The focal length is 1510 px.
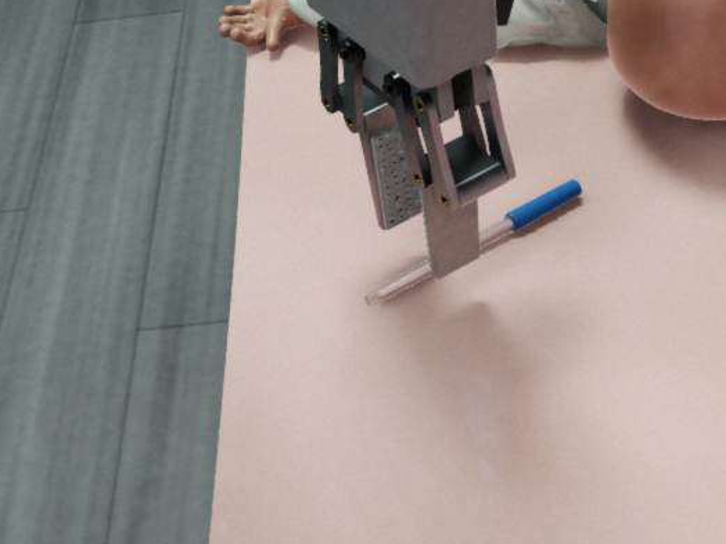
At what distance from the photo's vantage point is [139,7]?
2.405 m

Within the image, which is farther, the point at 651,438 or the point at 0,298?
the point at 0,298

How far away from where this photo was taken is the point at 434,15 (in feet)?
1.869

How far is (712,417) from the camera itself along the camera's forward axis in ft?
2.063

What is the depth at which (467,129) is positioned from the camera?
64.3cm

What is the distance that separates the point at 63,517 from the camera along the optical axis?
1.623m

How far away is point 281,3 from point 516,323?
28.6cm

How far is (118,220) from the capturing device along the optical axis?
199.9 centimetres

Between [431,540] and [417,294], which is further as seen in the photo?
[417,294]

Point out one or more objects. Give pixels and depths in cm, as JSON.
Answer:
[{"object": "thermometer", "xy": [563, 197], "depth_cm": 73.6}]

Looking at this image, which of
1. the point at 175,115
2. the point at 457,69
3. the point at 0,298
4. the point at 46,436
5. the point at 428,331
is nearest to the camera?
the point at 457,69

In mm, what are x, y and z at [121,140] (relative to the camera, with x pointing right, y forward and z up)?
(-344, 2137, 187)

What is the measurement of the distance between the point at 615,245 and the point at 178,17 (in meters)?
1.746

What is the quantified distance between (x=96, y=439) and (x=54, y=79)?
76.9 centimetres

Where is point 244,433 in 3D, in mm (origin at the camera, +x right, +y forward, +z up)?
(-52, 655, -71)

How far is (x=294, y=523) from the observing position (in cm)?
61.4

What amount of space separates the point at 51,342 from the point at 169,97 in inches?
20.12

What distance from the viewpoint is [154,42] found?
7.616ft
